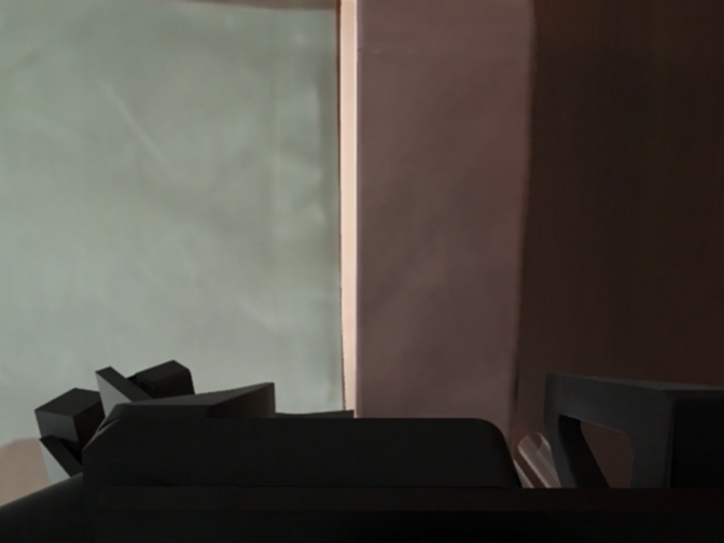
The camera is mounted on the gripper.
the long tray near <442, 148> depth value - 18.5 centimetres
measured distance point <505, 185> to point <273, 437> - 9.1 centimetres
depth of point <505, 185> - 19.1 centimetres
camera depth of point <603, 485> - 18.9 centimetres
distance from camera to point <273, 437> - 13.2 centimetres
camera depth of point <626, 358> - 27.7 centimetres
